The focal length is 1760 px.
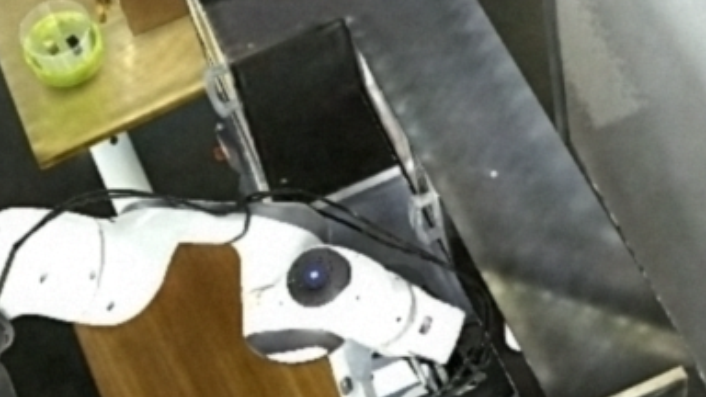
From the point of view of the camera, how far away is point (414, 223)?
78.86 inches

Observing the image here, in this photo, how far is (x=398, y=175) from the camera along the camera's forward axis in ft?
7.827

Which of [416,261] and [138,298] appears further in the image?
[416,261]

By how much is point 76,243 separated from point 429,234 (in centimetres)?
46.6

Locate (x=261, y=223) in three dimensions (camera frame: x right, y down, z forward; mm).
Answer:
(-100, 27, 1943)

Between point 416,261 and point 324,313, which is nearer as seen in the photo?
point 324,313

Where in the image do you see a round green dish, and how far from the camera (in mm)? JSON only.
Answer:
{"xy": [89, 67], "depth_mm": 2730}

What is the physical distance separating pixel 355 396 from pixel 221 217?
0.262 meters

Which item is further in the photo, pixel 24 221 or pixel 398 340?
pixel 398 340

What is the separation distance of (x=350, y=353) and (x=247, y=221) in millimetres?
204

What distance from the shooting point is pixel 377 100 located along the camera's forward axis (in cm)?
216.1

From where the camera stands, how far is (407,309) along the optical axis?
1929mm

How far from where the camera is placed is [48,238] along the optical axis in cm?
174.5

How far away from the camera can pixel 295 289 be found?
6.104 ft

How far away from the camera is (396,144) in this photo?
2.129m

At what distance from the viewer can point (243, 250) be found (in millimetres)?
1962

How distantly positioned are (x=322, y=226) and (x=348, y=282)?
0.456 feet

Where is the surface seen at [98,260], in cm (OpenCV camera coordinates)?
(-25.6, 6.2, 176.7)
